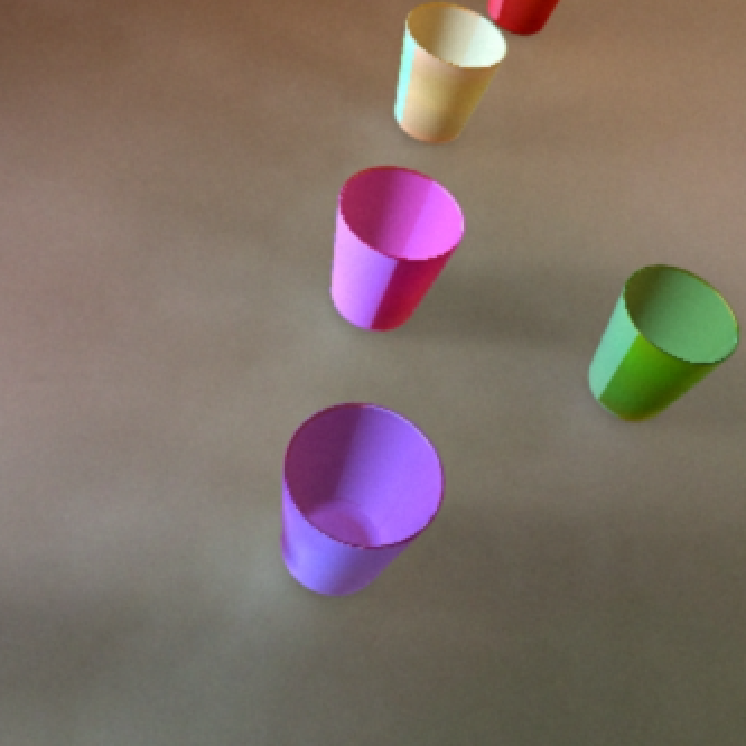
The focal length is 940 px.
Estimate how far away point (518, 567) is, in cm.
52.1
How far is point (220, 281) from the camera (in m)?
0.58
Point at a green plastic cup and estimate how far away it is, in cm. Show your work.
Location: (659, 357)
Edges: (591, 388), (714, 288)
Span in pixels = √((714 − 591)² + (388 − 288)²) = 159 px
Actual span ≈ 9.9 cm
Depth = focal length × actual span ÷ span in pixels = 940 × 9.9 ÷ 159 = 58.5 cm
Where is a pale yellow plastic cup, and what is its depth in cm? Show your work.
Location: (446, 34)
Edges: (442, 142), (460, 6)
Span in pixels = √((460 − 442)² + (142 − 6)²) = 137 px
Actual span ≈ 10.1 cm
Depth = focal length × actual span ÷ span in pixels = 940 × 10.1 ÷ 137 = 69.3 cm
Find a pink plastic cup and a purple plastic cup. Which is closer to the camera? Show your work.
Pink plastic cup: pixel (390, 229), depth ≈ 60.1 cm
Purple plastic cup: pixel (386, 469), depth ≈ 48.3 cm
Comparison: 48.3 < 60.1
Closer to the camera: purple plastic cup
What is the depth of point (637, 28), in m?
0.93
